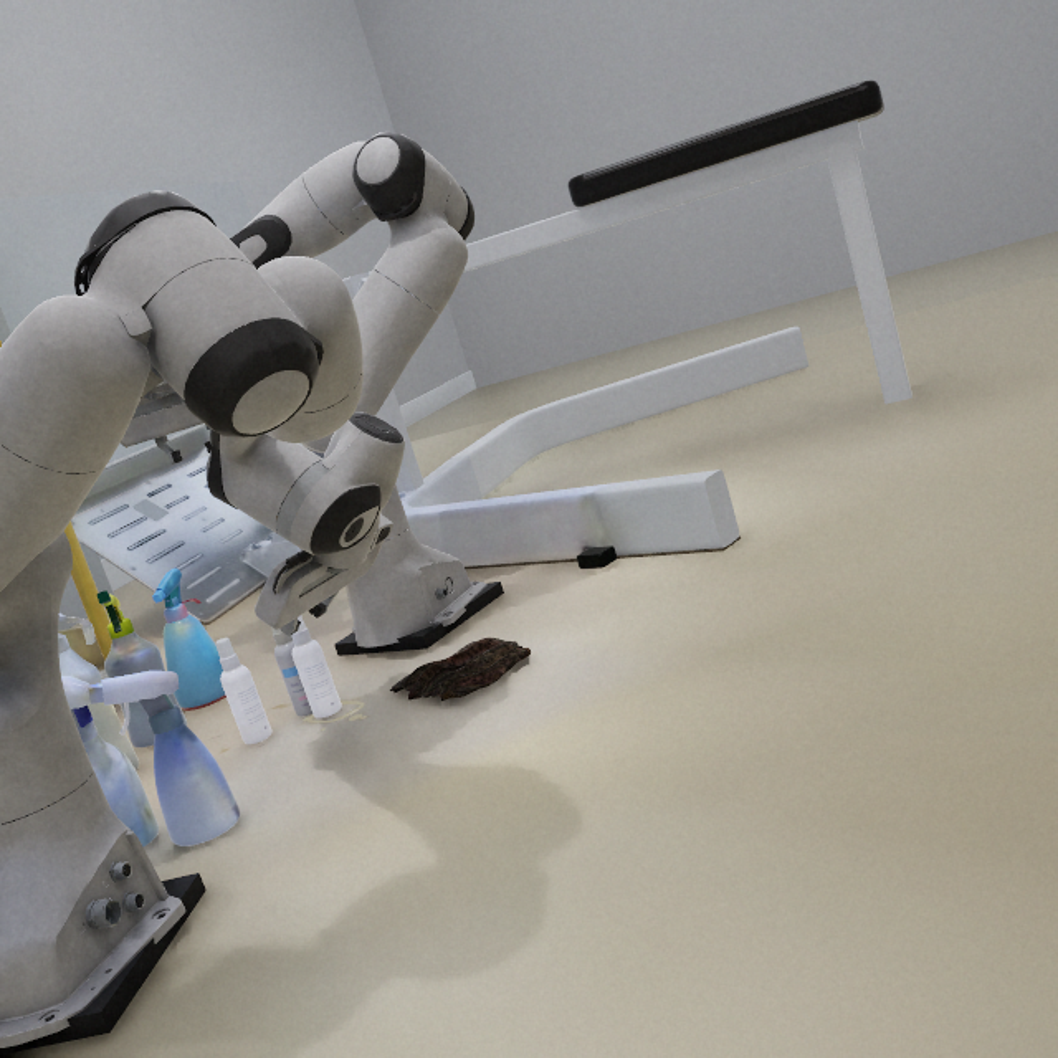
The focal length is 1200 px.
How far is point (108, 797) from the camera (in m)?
1.247
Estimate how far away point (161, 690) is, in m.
1.220
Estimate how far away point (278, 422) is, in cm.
92.2
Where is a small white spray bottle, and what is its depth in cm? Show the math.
Position in the image: (323, 696)
Edges: (304, 644), (329, 715)
Apparent span = sqrt((329 - 304)^2 + (715 - 644)^2) = 75 px
Real span: about 9.6 cm
Distance = focal length * real span / apparent span = 1200 * 9.6 / 75 = 153.6 cm
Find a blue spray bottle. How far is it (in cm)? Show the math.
Position in the image: (195, 786)
Edges: (170, 730), (210, 839)
Apparent span = sqrt((210 - 170)^2 + (839 - 730)^2) = 116 px
Real span: about 12.0 cm
Distance = focal length * real span / apparent span = 1200 * 12.0 / 116 = 124.1 cm
